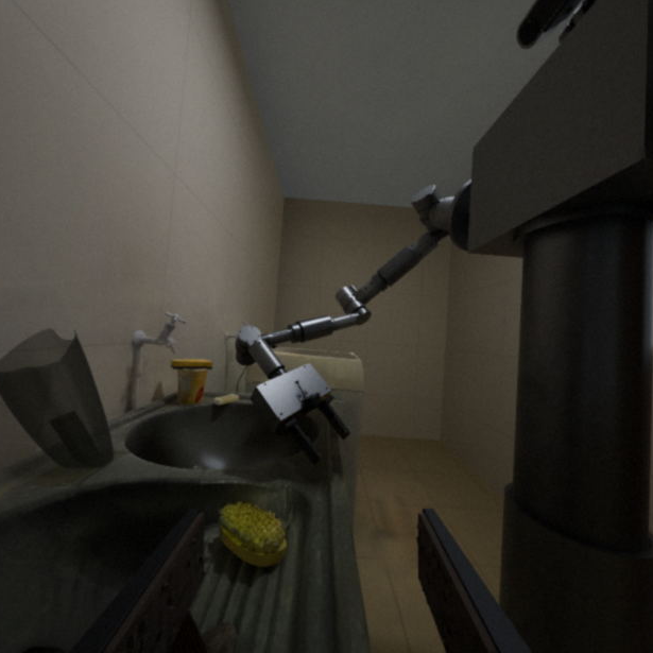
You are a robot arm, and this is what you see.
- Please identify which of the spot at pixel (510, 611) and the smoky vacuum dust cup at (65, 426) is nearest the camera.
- The spot at pixel (510, 611).
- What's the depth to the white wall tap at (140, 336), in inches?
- About 31.0 inches.
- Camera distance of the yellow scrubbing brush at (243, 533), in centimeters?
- About 36.7 centimeters.
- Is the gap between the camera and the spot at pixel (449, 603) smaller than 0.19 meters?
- Yep.
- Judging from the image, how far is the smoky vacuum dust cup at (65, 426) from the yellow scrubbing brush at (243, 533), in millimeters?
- About 357 millimeters.
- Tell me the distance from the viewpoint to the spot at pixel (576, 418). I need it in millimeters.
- About 335 millimeters.
